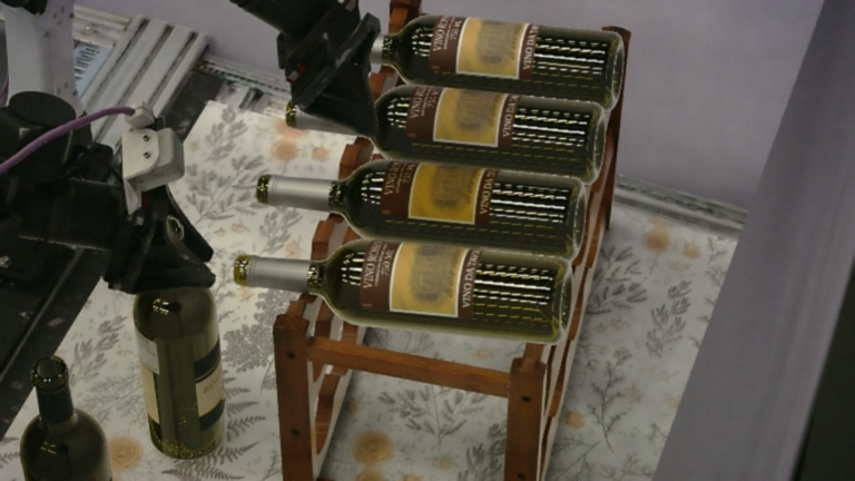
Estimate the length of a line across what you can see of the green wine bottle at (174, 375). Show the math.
Actual span ≈ 7.4 cm
Edge pixels: (141, 379), (222, 370)
Span in pixels = sqrt((222 - 141)^2 + (379 - 370)^2) = 81 px
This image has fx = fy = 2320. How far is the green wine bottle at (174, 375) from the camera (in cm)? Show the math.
Distance = focal length * actual span / span in pixels = 2320 * 7.4 / 81 = 212.0 cm
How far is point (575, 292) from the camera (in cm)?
217.1
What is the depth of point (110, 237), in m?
1.967
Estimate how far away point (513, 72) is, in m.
2.141
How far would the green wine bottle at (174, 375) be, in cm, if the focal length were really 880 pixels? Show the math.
Distance = focal length * actual span / span in pixels = 880 * 7.4 / 81 = 80.4 cm
